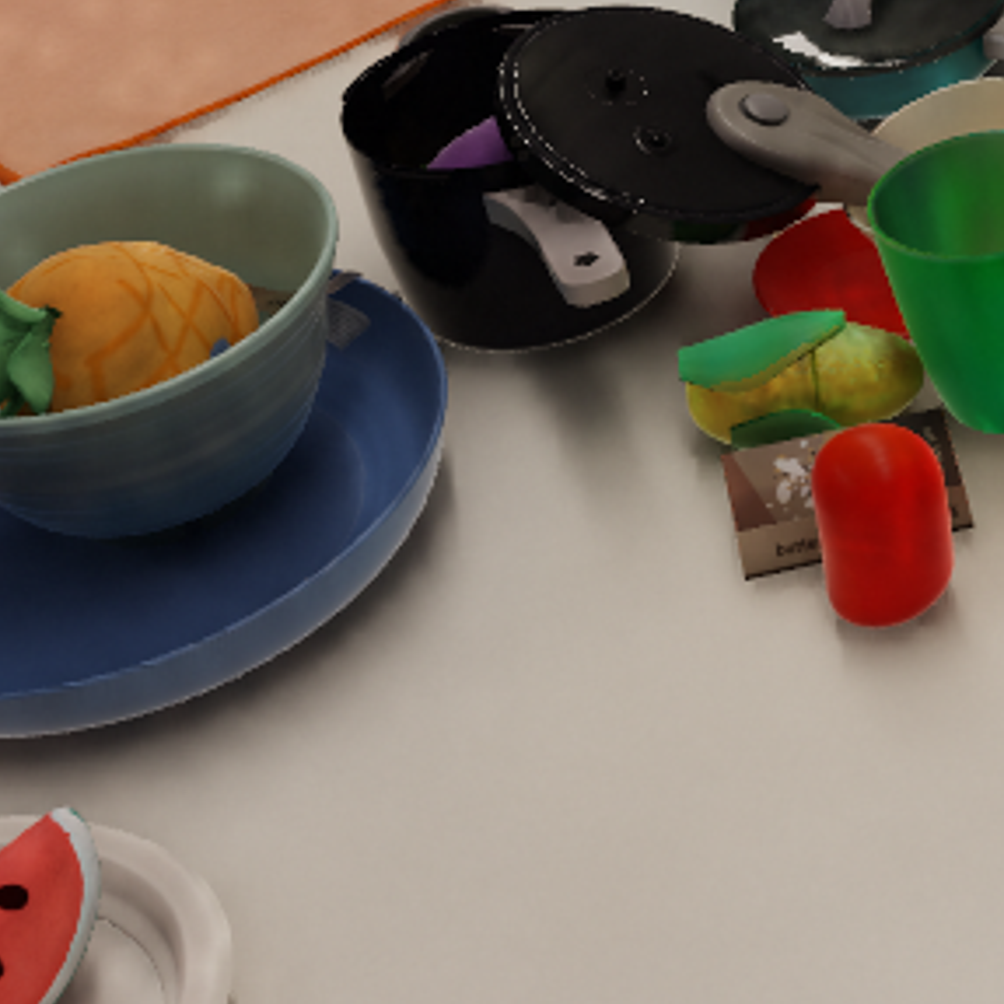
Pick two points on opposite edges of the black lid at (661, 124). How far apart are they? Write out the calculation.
Real span ≈ 12.2 cm
Edges: (510, 49), (818, 202)
Apparent span = √((818 − 510)² + (202 − 49)²) = 344 px
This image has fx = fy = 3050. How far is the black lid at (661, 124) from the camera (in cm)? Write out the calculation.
Distance from the camera = focal length × real span ÷ apparent span = 3050 × 12.2 ÷ 344 = 108.2 cm
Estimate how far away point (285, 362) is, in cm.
100.5
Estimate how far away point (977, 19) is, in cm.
119.3
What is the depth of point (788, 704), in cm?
94.1
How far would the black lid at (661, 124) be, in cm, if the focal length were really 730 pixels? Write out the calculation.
Distance from the camera = focal length × real span ÷ apparent span = 730 × 12.2 ÷ 344 = 25.9 cm
